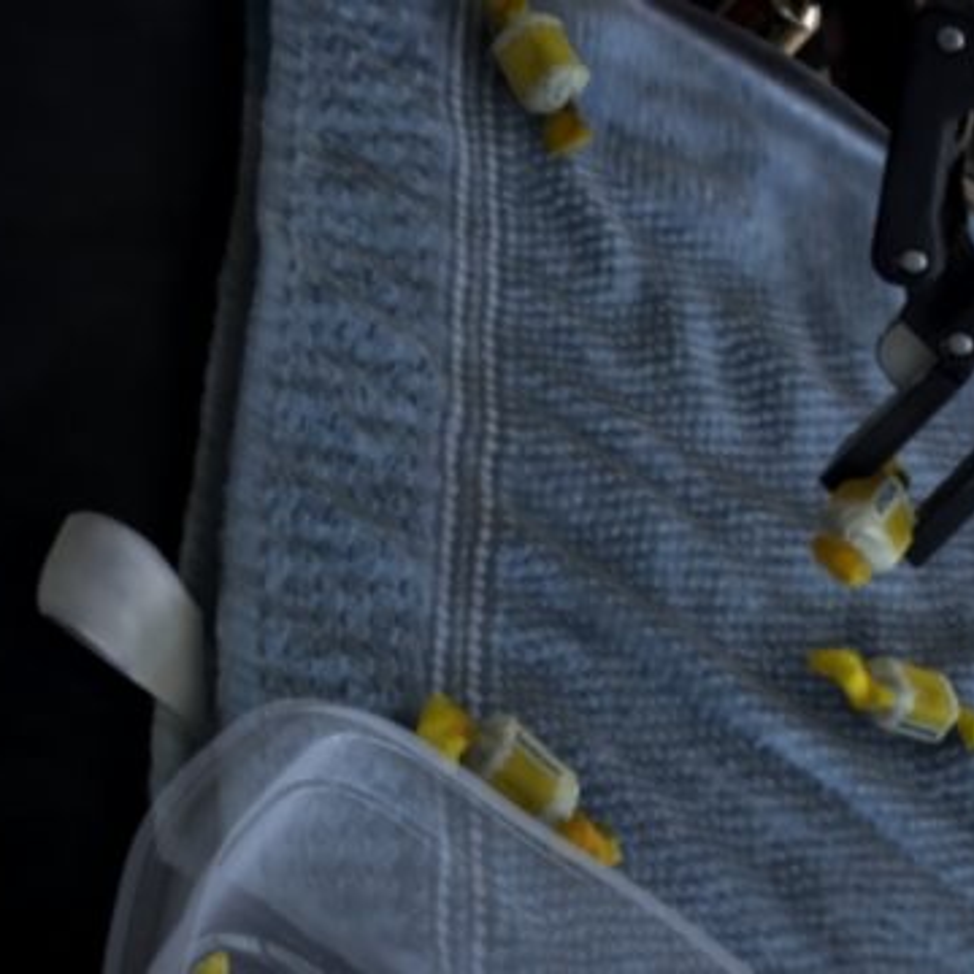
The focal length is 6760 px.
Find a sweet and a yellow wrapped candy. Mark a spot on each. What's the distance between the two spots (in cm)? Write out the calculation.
Sweet: at (875, 518), depth ≈ 135.0 cm
Yellow wrapped candy: at (550, 71), depth ≈ 156.8 cm
Gap in the image plane ≈ 12.6 cm
Depth gap = 156.8 - 135.0 = 21.8 cm
Distance = sqrt(gap in the image plane^2 + depth gap^2) = sqrt(12.6^2 + 21.8^2) = 25.2 cm
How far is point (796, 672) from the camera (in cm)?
148.4
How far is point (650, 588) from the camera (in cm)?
146.5
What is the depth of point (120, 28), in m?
1.494
